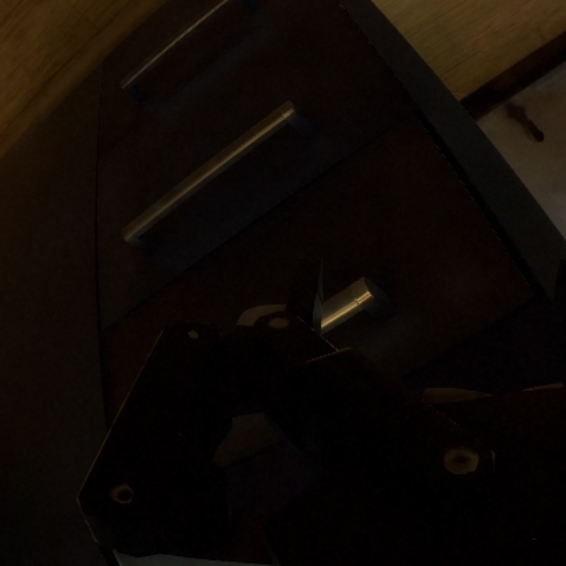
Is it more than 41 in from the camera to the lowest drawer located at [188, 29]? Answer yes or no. No
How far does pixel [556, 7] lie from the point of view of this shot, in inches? 35.3 in.
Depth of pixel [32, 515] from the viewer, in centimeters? It's 40.8 cm away.
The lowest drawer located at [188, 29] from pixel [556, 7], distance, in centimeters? The distance is about 85.7 cm.
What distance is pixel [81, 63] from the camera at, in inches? Roughly 31.2 in.
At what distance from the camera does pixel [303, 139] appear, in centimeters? The camera is 37.4 cm from pixel [303, 139].
